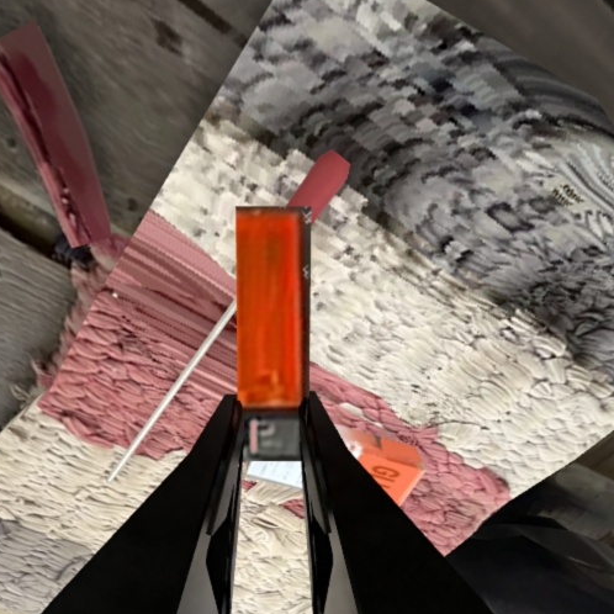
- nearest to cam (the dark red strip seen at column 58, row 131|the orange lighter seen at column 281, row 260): The orange lighter.
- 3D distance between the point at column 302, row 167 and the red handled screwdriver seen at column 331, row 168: 1.7 centimeters.
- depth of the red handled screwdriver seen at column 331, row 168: 17.6 centimeters.
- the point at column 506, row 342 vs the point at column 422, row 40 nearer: The point at column 422, row 40.
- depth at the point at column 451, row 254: 20.9 centimeters.
